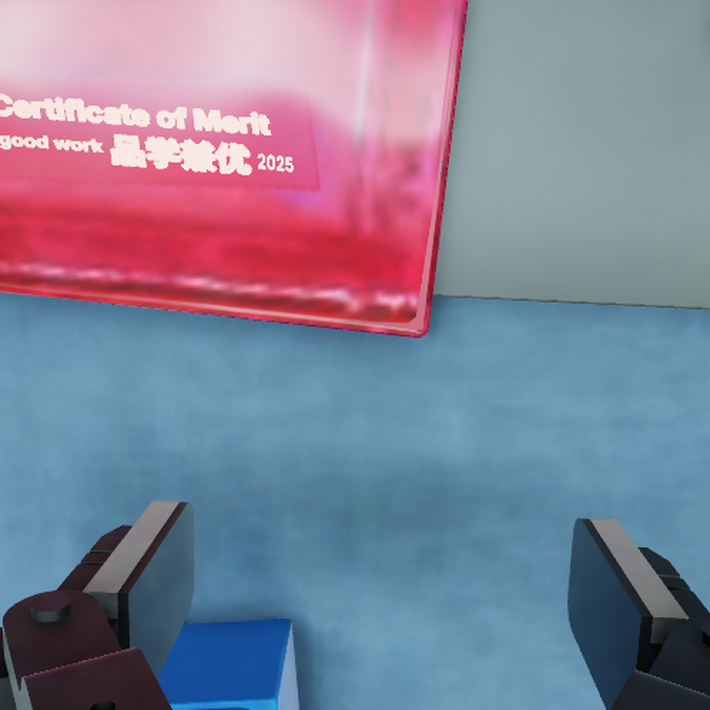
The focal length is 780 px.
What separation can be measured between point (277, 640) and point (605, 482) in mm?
99

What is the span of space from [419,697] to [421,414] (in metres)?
0.09

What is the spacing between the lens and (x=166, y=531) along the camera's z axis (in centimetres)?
13.1

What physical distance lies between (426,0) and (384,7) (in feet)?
0.04

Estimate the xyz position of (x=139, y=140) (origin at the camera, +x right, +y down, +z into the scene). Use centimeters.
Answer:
(-5.2, -5.2, 18.8)

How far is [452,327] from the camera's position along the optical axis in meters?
0.21

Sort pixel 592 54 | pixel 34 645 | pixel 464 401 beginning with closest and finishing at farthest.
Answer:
pixel 34 645 → pixel 592 54 → pixel 464 401

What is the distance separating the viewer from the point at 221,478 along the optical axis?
0.707ft

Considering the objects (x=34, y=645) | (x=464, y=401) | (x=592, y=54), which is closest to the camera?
(x=34, y=645)

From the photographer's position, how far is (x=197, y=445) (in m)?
0.21

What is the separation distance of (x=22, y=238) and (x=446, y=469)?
126 mm

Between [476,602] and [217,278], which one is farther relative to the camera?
[476,602]

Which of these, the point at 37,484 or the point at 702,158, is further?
the point at 37,484

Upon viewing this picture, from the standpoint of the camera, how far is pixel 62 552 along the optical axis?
220 mm

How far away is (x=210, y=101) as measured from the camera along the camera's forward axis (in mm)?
186

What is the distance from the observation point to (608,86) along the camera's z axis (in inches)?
7.49

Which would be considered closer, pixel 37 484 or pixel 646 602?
pixel 646 602

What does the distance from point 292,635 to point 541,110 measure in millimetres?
158

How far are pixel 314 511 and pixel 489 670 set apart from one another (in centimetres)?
7.0

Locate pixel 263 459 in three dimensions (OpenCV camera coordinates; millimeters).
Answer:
(-25, 29, 214)

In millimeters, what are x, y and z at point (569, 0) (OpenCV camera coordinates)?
(52, -86, 187)

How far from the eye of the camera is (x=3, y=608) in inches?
8.82

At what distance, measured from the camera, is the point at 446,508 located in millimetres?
216
